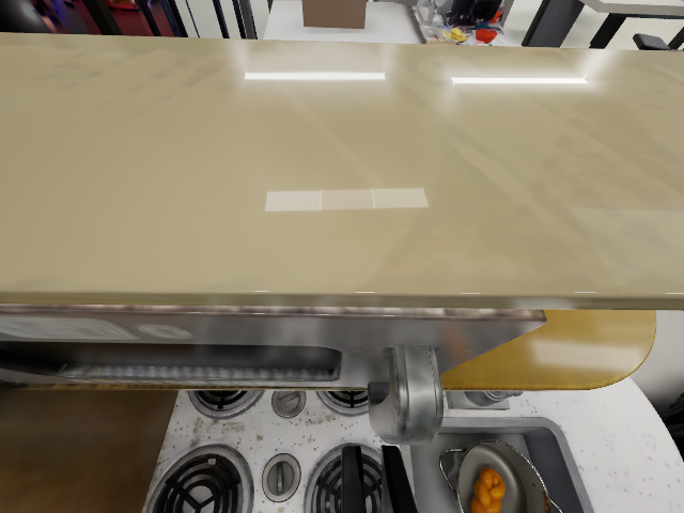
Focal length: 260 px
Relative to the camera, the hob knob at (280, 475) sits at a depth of 352 mm.
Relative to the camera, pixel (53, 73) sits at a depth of 119 mm.
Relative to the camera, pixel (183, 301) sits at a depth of 66 mm.
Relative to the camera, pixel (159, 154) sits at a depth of 89 mm.
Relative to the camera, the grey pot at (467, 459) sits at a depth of 435 mm.
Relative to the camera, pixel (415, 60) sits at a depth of 134 mm.
